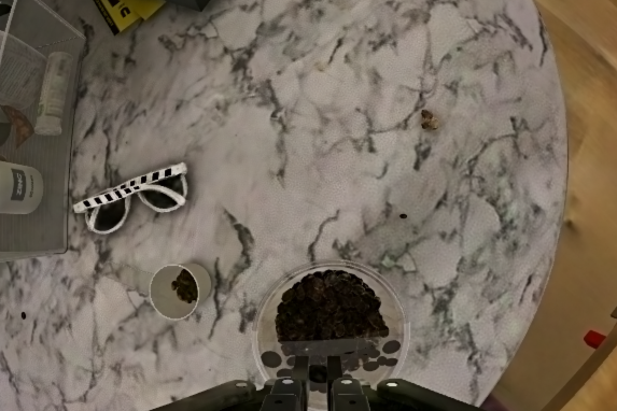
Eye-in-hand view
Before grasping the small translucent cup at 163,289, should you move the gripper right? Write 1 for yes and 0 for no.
0
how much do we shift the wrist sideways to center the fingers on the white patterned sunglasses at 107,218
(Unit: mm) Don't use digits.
Two hundred twelve millimetres left
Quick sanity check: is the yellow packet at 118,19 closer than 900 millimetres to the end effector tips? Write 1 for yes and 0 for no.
1
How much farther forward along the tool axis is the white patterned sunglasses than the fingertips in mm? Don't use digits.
One hundred fifty-five millimetres
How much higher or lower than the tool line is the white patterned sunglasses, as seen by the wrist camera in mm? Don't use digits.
Ninety-one millimetres up
